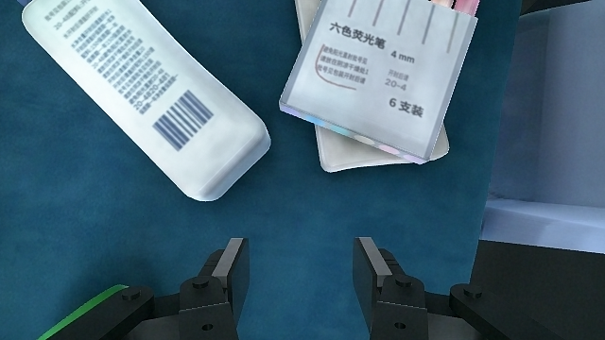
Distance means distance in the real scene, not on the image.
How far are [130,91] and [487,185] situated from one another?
233 millimetres

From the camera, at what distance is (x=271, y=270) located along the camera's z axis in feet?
0.778

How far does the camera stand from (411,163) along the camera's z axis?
24.8 cm

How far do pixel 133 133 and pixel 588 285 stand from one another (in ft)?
1.185

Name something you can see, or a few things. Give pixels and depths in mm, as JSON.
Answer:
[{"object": "multicolored highlighter pack", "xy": [398, 82], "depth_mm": 217}, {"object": "white bottle", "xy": [161, 122], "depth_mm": 206}, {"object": "white flat box", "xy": [361, 155], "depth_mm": 227}]

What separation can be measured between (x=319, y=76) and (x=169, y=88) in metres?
0.086

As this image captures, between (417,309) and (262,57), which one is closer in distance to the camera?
(417,309)

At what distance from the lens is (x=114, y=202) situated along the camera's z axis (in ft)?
0.793

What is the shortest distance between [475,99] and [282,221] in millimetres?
158

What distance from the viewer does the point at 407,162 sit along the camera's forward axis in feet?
0.797

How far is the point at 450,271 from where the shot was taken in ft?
0.783

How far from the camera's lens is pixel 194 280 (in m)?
0.110

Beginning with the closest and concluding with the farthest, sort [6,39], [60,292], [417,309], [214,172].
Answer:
[417,309] < [214,172] < [60,292] < [6,39]

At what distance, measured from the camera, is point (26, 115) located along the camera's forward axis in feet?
0.816

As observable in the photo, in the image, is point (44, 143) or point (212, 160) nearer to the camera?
point (212, 160)

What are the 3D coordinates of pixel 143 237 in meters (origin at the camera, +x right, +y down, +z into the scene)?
(-0.104, 0.044, 0.239)

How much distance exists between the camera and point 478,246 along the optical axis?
0.491m

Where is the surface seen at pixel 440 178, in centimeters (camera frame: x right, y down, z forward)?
(9.4, 0.5, 24.7)
